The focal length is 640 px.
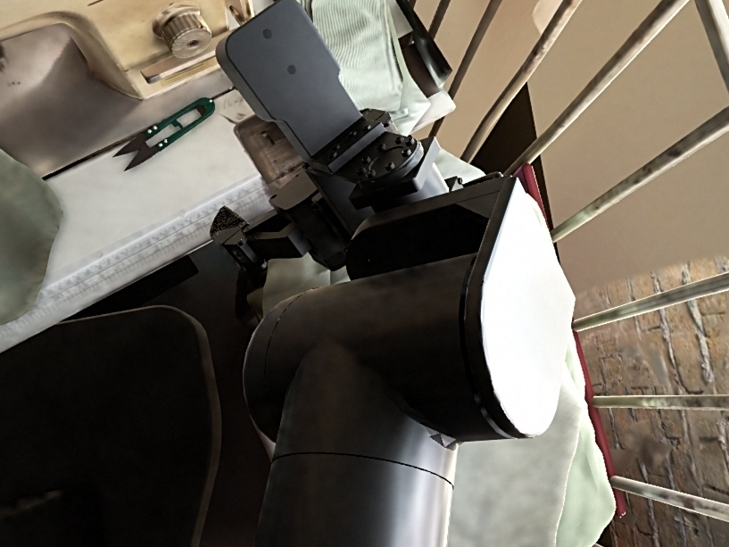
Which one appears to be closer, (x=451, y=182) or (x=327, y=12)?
(x=451, y=182)

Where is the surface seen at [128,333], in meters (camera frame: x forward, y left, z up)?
(1.225, 0.426, -0.112)

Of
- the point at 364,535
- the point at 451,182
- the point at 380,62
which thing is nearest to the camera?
the point at 364,535

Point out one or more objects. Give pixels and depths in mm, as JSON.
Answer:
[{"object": "sewing machine dial", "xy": [186, 29], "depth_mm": 672}, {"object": "green handled thread snips", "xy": [208, 110], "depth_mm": 787}]

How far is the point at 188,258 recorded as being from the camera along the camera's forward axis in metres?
1.45

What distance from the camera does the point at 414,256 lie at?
0.31m

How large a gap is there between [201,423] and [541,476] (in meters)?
0.76

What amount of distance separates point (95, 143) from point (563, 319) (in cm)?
65.1

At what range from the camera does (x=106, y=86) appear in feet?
2.59

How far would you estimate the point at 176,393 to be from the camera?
121.1cm

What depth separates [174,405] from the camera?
1207 millimetres

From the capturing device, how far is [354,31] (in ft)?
2.48

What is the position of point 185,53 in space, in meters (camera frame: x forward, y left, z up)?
(0.701, 0.181, 0.224)

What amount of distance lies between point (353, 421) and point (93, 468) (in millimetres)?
1094

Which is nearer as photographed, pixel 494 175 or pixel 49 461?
pixel 494 175

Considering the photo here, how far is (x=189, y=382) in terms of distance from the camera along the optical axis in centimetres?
121.6

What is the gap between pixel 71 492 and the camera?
1.09 m

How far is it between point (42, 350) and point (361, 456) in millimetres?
1134
